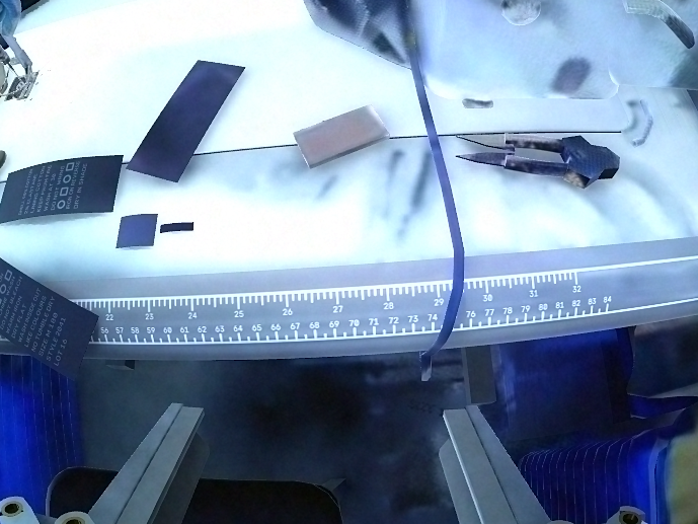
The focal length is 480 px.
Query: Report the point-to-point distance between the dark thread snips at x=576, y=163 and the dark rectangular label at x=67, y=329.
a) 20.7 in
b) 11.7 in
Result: b)
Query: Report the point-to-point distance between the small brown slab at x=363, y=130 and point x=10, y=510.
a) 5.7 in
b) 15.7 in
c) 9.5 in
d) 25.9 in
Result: c)
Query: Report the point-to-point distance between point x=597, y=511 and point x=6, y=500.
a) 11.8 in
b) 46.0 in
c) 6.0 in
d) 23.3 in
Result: d)
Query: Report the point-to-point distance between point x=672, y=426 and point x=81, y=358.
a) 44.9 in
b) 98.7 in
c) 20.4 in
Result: c)
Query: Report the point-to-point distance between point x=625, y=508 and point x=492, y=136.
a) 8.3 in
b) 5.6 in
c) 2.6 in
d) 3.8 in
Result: a)
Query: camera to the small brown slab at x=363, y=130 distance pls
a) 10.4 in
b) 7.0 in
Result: a)
